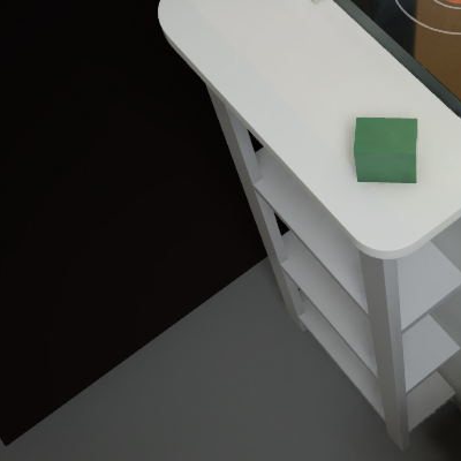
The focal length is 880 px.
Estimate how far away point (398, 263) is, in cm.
74.9
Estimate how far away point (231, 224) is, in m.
1.196
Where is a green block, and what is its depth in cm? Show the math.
Position in the image: (391, 164)
Edges: (386, 117), (386, 183)
Apparent size = 183 - 117 = 66 px
True size ≈ 4.4 cm
Distance = focal length * true size / apparent size = 880 * 4.4 / 66 = 58.7 cm
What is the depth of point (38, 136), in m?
1.292
